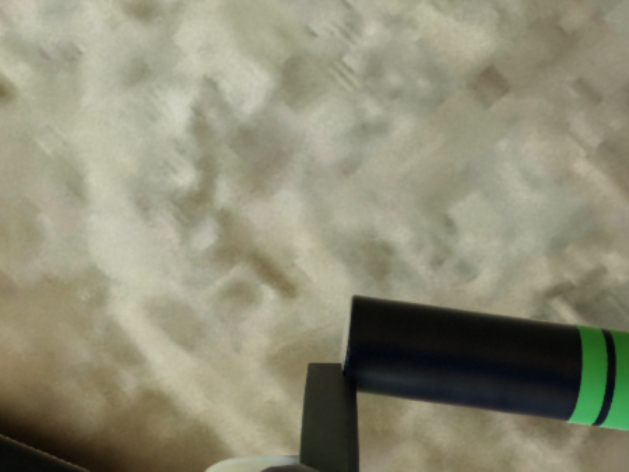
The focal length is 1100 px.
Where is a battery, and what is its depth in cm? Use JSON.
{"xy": [611, 394], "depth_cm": 15.5}
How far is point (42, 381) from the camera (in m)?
0.196
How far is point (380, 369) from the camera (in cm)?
15.5
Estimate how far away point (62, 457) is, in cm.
19.8
